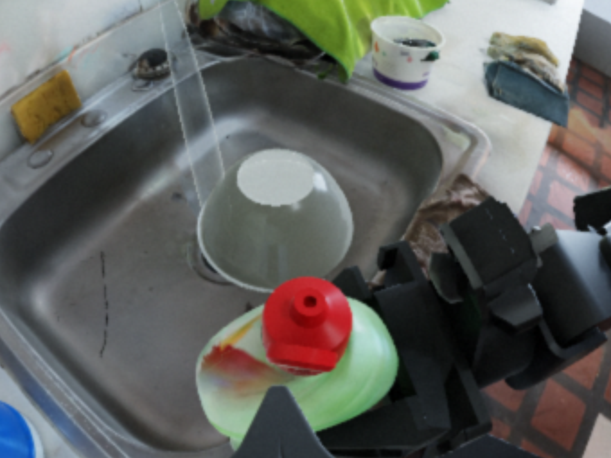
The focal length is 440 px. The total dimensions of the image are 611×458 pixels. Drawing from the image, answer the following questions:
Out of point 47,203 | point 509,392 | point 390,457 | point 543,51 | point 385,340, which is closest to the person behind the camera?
point 385,340

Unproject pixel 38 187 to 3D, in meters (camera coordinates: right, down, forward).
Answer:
(-0.357, -0.064, 0.515)

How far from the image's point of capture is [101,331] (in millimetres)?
519

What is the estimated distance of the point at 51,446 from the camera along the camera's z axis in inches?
12.27

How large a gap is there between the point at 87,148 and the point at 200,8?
0.333 metres

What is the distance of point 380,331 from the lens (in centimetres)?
16.4

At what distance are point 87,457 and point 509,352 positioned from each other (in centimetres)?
33.9

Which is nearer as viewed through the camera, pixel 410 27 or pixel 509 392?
pixel 410 27

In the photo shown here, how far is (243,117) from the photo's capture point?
0.780 m

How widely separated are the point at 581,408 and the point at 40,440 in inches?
65.75

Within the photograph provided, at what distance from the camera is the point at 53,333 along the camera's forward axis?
1.640ft

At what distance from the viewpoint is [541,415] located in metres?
1.291

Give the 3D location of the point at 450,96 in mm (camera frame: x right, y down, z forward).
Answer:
(234, -213, 660)

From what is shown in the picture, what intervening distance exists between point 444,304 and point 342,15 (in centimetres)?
58.3

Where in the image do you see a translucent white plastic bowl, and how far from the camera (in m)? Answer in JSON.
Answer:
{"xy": [259, 209], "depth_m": 0.542}

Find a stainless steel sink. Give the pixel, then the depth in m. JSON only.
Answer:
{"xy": [94, 155], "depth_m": 0.579}

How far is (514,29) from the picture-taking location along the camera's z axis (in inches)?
34.22

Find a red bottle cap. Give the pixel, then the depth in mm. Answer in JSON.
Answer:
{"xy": [315, 329], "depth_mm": 123}

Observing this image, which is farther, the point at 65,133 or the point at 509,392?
the point at 509,392

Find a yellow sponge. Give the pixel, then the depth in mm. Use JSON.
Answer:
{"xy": [38, 119], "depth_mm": 552}

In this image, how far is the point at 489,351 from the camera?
188 mm
